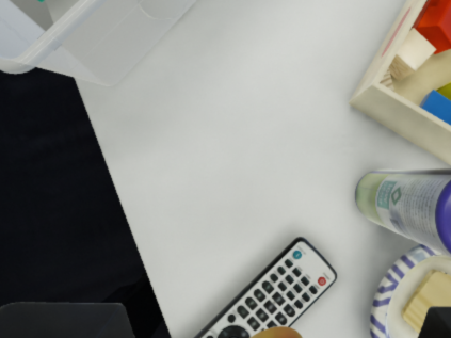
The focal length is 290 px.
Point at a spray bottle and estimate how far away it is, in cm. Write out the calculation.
Position in the image: (427, 208)
Opposite edges: (434, 250), (447, 168)
Span in the image = sqrt((447 - 434)^2 + (250 - 168)^2) = 83 px
Real span: about 4.7 cm
Depth = focal length * real span / span in the image = 290 * 4.7 / 83 = 16.4 cm
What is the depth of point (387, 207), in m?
0.20
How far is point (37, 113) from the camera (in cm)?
101.6
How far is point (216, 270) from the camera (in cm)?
26.7
